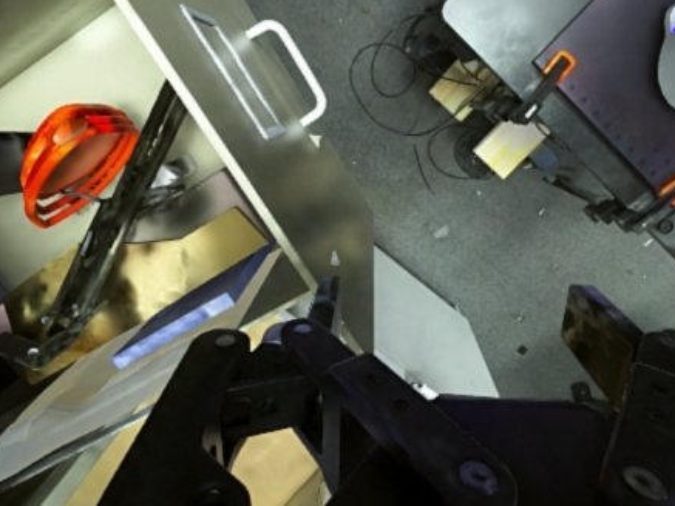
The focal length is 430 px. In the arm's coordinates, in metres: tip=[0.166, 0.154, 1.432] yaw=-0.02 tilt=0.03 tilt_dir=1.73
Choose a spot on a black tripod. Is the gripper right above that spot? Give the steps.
Black tripod: at (119, 212)
Where the gripper would land: (382, 114)
Gap right in the image ≈ -0.249 m
Gap up in the image ≈ -0.037 m
Image right, in the arm's axes = (cos(yaw), sin(yaw)) = (cos(-0.02), sin(-0.02)) = (1.000, -0.020)
Image up, in the arm's axes = (-sin(yaw), cos(yaw)) = (0.020, 1.000)
Move = gap right * image right + gap up * image up = -0.249 * (1.000, -0.020) + (-0.037) * (0.020, 1.000) = (-0.250, -0.032) m
New position = tip + move = (0.166, 0.154) + (-0.250, -0.032) = (-0.084, 0.122) m
Length of the move = sqrt((-0.250)^2 + (-0.032)^2) = 0.252 m
Lined up (within 0.02 m)? 0.252 >= 0.02, so no
